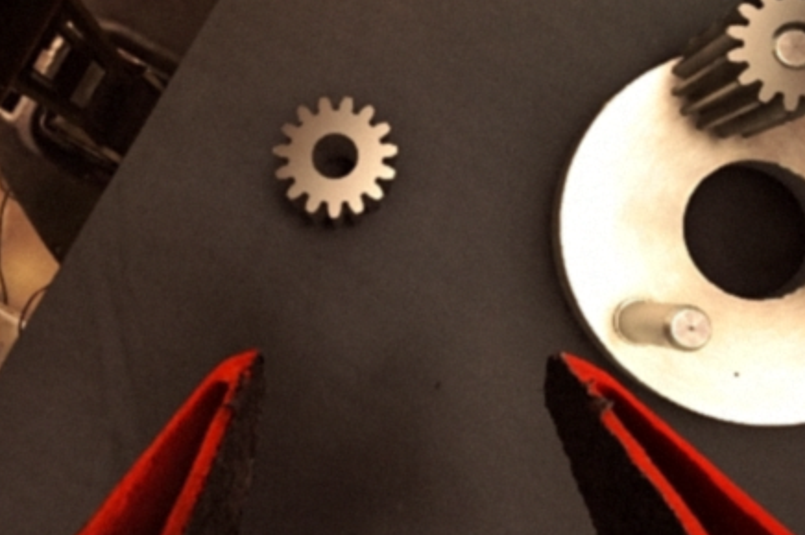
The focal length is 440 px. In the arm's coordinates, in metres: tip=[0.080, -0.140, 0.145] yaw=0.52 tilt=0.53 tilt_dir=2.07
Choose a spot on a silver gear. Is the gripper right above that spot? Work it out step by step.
Silver gear: pixel (720, 72)
Where the gripper would land: (383, 339)
Offset right in the picture: about 0.109 m
Offset up in the picture: about 0.090 m
Picture right, in the arm's axes = (cos(yaw), sin(yaw)) = (cos(0.52), sin(0.52)) = (0.868, 0.497)
Picture up, in the arm's axes = (-sin(yaw), cos(yaw)) = (-0.497, 0.868)
Move = offset right * picture right + offset up * picture up = 0.109 * (0.868, 0.497) + 0.090 * (-0.497, 0.868) = (0.050, 0.132) m
Target = tip + move = (0.080, -0.140) + (0.050, 0.132) = (0.130, -0.008) m
Length of the move = sqrt(0.050^2 + 0.132^2) = 0.141 m
Lined up (within 0.02 m)? 0.141 >= 0.02, so no
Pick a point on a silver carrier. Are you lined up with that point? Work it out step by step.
Silver carrier: pixel (641, 126)
Where the gripper would land: (383, 339)
Offset right in the picture: about 0.095 m
Offset up in the picture: about 0.079 m
Picture right, in the arm's axes = (cos(yaw), sin(yaw)) = (cos(0.52), sin(0.52)) = (0.868, 0.497)
Picture up, in the arm's axes = (-sin(yaw), cos(yaw)) = (-0.497, 0.868)
Move = offset right * picture right + offset up * picture up = 0.095 * (0.868, 0.497) + 0.079 * (-0.497, 0.868) = (0.043, 0.116) m
Target = tip + move = (0.080, -0.140) + (0.043, 0.116) = (0.123, -0.024) m
Length of the move = sqrt(0.043^2 + 0.116^2) = 0.124 m
Lined up (within 0.02 m)? 0.124 >= 0.02, so no
